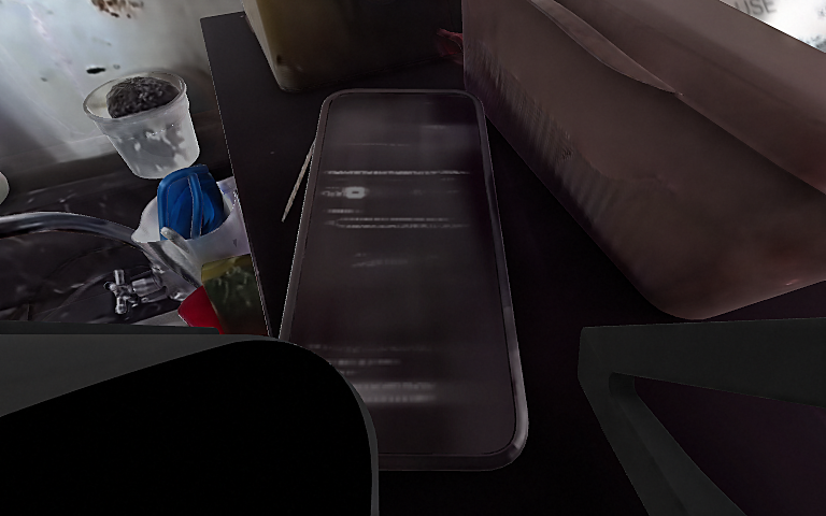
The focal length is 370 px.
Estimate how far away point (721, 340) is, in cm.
5.3
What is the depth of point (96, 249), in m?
0.44
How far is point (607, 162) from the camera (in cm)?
13.4
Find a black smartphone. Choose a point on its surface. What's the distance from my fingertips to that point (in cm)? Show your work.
Where the fingertips would meet: at (400, 352), depth ≈ 9.6 cm
Black smartphone: at (394, 166), depth ≈ 16.3 cm
Forward = object depth - fingertip depth = 16.3 - 9.6 = 6.7 cm
Right of the fingertips ≈ -0.5 cm
Down from the fingertips ≈ -6.6 cm
Total distance = √(forward² + right² + down²) = √(6.7² + (-0.5)² + (-6.6)²) = 9.4 cm
